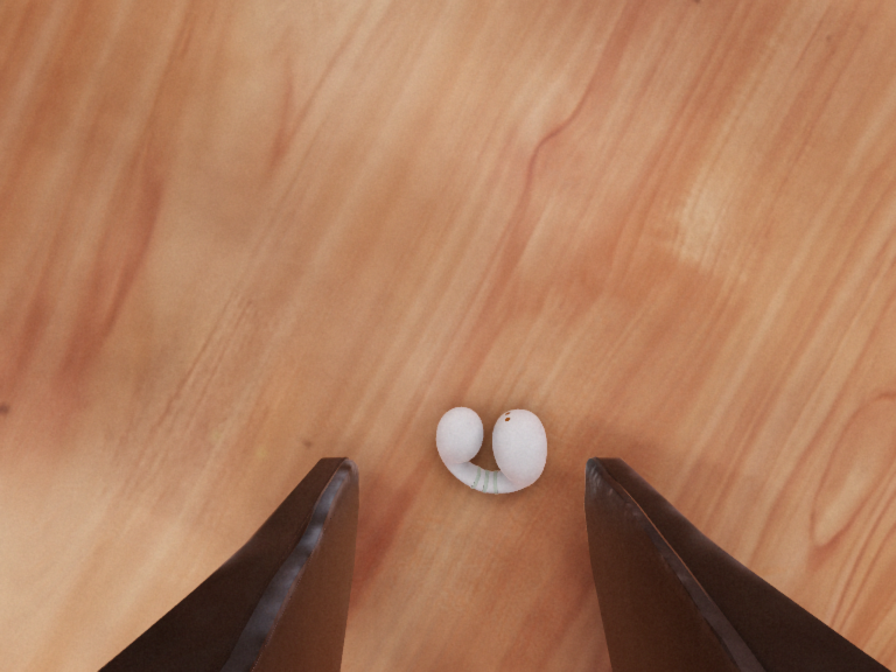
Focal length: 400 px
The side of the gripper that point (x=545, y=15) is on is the right.
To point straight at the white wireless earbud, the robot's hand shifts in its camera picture up.
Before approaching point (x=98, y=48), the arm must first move 9.7 cm to the left and 10.5 cm up.
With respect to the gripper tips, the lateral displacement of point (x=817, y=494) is 9.3 cm to the right.
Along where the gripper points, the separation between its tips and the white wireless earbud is 1.3 cm.
